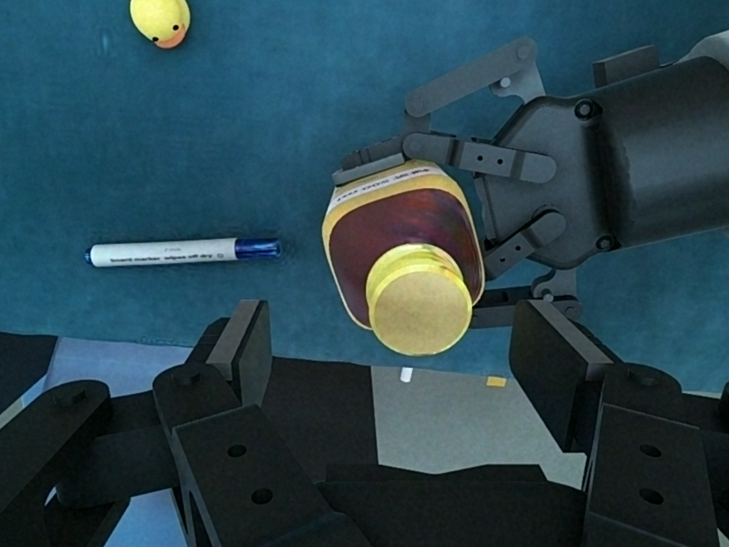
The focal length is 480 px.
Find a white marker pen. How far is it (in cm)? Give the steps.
Pixel: (180, 256)
Edges: (84, 256), (234, 249)
Span in the image = √((234 - 84)² + (256 - 249)²) = 150 px
Real span ≈ 11.4 cm
Depth = focal length · real span / span in the image = 480 · 11.4 / 150 = 36.5 cm
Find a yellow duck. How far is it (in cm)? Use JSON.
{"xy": [167, 11], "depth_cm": 29.3}
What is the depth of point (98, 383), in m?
0.087
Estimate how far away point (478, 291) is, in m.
0.193
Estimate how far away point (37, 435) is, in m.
0.073
